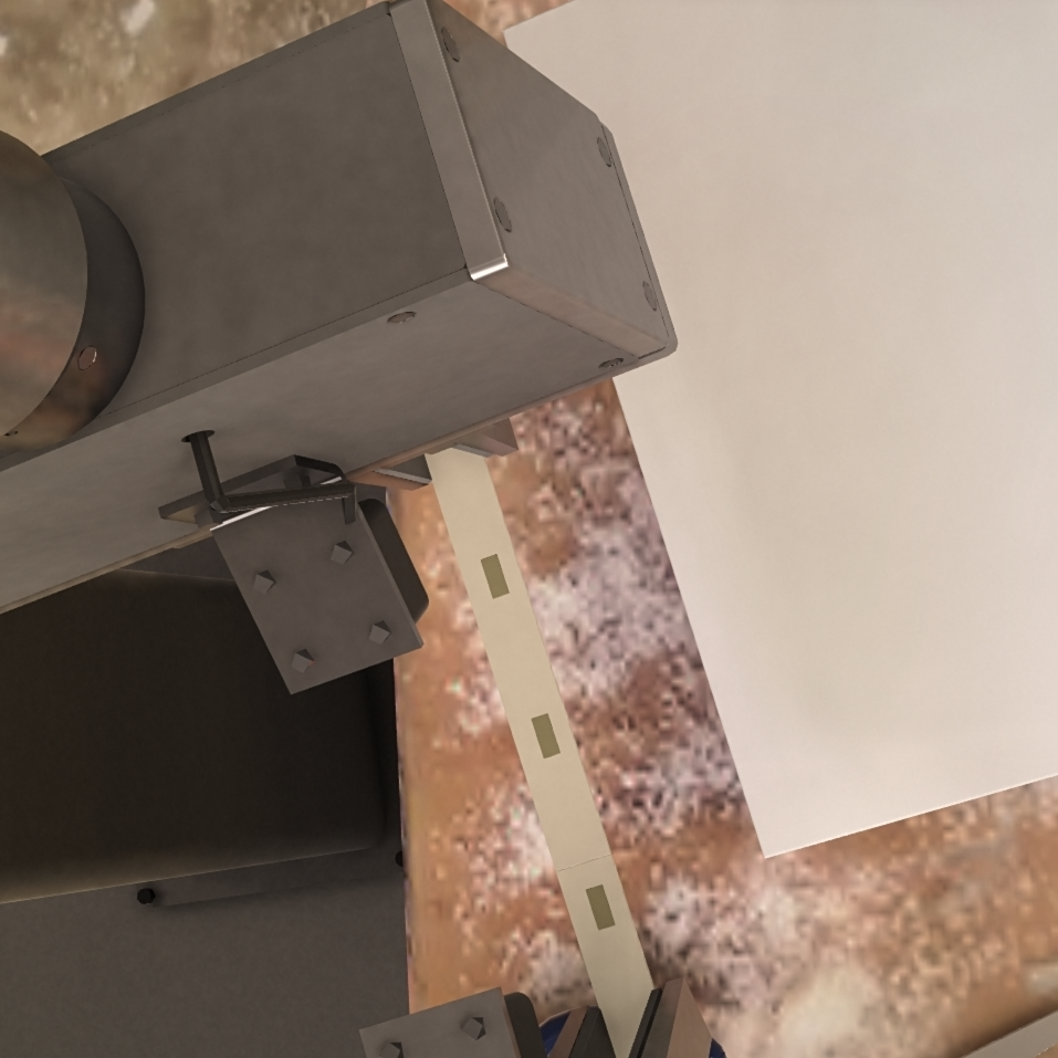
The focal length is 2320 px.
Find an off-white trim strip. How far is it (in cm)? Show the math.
Pixel: (516, 673)
Endpoints: (519, 759), (575, 741)
Apparent size = √((575 - 519)² + (759 - 741)²) = 59 px
True size ≈ 1.3 cm
Distance = focal length × true size / apparent size = 2320 × 1.3 / 59 = 51.1 cm
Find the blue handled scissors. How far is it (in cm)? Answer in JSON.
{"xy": [1024, 1050], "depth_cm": 55.2}
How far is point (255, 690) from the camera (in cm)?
127.8
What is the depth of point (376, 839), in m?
1.41
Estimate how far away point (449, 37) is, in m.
0.33
